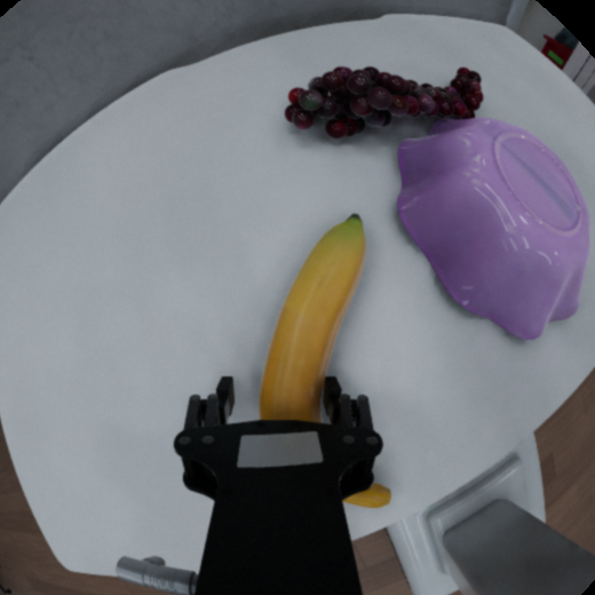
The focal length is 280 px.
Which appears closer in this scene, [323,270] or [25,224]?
[323,270]

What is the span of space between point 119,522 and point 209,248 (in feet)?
0.880

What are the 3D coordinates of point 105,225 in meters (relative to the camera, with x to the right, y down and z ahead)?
(-0.192, -0.077, 0.234)

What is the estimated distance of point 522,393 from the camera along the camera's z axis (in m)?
0.170

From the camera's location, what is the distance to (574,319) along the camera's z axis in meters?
0.179

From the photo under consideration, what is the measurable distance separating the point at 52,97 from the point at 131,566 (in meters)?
0.517

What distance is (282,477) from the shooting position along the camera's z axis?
86mm

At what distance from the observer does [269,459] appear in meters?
0.095

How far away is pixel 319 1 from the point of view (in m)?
0.277

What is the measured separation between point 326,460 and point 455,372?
0.136 m

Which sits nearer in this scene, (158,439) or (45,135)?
(158,439)

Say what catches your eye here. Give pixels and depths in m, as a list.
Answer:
- dark red grapes [375,95]: 0.170 m
- yellow banana [315,320]: 0.157 m

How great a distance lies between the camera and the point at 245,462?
0.302 feet

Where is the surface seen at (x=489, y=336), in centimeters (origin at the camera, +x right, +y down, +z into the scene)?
(15.0, 2.7, 18.4)

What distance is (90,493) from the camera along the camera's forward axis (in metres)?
0.171

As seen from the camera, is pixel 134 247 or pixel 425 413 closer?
pixel 425 413

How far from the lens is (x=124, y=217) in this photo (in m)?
0.234

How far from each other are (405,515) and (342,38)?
1.828 feet
